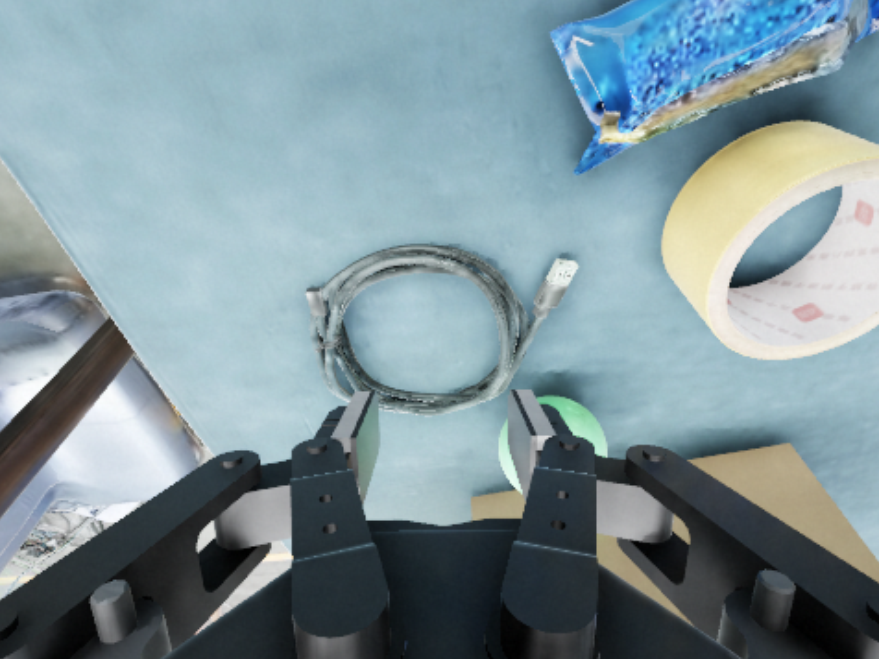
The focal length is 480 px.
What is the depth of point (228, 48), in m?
0.187
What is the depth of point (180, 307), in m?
0.260
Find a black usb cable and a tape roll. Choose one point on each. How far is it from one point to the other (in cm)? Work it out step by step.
Black usb cable: pixel (506, 318), depth ≈ 25.4 cm
Tape roll: pixel (815, 303), depth ≈ 22.9 cm
Gap in the image plane ≈ 14.4 cm
Depth gap = 25.4 - 22.9 = 2.5 cm
Total distance = √(gap in the image plane² + depth gap²) = √(14.4² + 2.5²) = 14.6 cm
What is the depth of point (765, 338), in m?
0.221
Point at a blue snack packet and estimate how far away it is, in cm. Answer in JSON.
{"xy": [782, 35], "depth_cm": 15.5}
